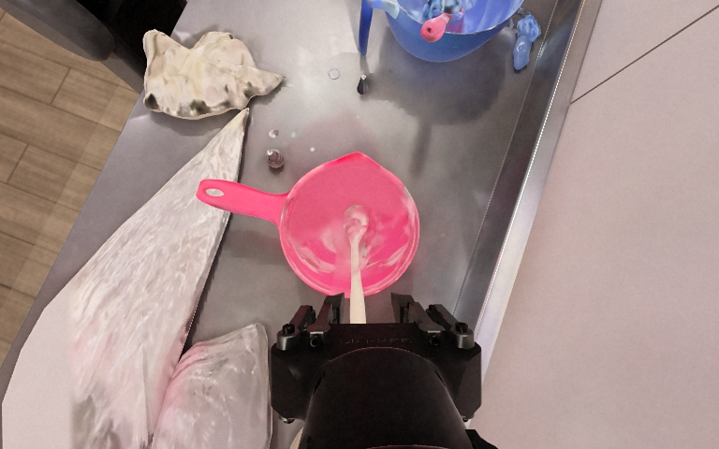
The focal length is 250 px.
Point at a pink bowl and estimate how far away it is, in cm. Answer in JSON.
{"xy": [380, 195], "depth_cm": 35.8}
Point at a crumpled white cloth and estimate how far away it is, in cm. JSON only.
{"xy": [226, 72], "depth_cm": 36.6}
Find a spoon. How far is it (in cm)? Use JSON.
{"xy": [351, 223], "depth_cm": 35.5}
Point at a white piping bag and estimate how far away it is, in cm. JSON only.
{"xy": [133, 345], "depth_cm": 31.9}
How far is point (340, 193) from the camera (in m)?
0.369
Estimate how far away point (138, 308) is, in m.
0.326
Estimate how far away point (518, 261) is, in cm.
30.5
